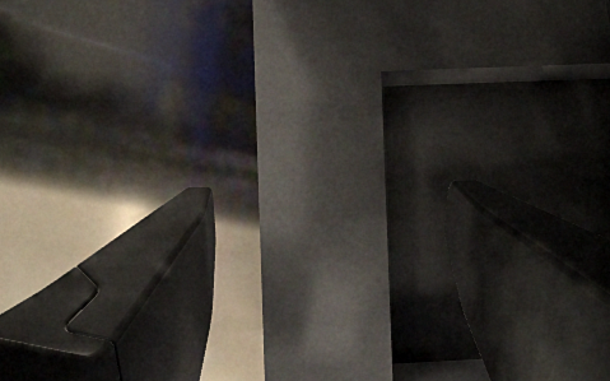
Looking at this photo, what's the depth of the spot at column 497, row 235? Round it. 9 cm.
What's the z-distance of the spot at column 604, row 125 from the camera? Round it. 12 cm.
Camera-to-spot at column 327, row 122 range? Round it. 11 cm.
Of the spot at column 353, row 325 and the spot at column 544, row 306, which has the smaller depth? The spot at column 544, row 306.
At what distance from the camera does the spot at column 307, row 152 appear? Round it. 11 cm.
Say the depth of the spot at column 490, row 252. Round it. 9 cm.
